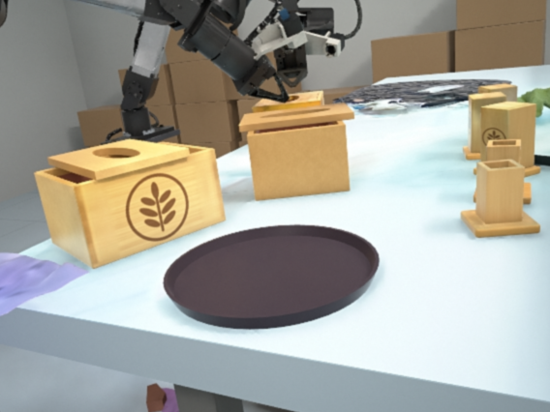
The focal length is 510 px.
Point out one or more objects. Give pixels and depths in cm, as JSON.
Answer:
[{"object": "wooden box", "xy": [192, 191], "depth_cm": 55.0}]

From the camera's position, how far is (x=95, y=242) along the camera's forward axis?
1.598 ft

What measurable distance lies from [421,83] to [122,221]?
1.331 meters

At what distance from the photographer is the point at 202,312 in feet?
1.187

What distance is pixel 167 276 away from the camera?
429 millimetres

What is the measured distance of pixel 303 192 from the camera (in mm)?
641

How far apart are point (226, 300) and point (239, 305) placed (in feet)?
0.049

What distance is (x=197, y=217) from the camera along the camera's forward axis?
559mm

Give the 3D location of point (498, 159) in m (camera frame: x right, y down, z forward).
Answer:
(0.230, -0.048, 0.535)

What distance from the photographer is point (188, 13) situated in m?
0.742

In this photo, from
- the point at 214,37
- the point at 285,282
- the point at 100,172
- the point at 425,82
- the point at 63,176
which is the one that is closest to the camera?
the point at 285,282

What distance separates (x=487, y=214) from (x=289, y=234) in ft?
0.603

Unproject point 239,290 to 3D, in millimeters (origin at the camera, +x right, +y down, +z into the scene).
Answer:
(-28, 68, 409)

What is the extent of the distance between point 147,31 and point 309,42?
0.354m

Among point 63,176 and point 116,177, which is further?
point 63,176

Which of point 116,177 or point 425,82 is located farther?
point 425,82

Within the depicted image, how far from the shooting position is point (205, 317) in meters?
0.363

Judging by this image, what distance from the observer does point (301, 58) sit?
1071 millimetres
